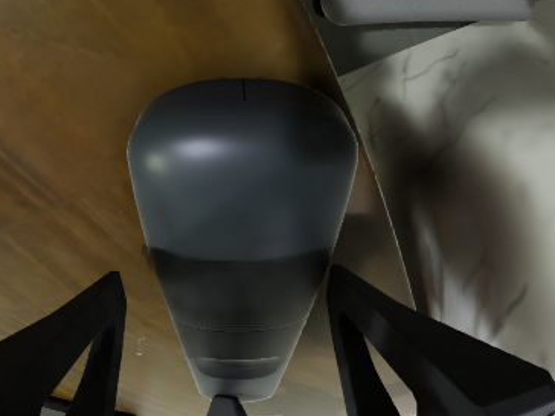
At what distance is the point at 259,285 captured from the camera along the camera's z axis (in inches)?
4.00

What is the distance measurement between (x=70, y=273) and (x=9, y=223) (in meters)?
0.03

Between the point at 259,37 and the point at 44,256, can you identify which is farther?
the point at 44,256

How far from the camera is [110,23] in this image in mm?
72

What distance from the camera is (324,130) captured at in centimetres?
7.7

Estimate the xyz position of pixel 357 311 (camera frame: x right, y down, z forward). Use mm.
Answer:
(21, 26, 94)

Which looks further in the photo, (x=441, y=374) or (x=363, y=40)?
(x=363, y=40)

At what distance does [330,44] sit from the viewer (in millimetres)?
839

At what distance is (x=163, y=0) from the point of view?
7.1 centimetres

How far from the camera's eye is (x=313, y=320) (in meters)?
0.17

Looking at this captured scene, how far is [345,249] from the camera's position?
13.6cm

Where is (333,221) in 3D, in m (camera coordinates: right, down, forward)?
(0.013, 0.003, 0.092)

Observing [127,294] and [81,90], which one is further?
[127,294]

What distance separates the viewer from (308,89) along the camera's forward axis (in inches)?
3.40

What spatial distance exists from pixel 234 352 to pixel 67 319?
0.08m

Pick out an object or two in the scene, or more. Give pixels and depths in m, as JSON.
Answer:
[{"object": "dark grey remote cover", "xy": [215, 258], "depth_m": 0.091}]

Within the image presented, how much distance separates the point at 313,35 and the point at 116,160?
0.203 feet

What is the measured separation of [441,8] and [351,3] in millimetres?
178
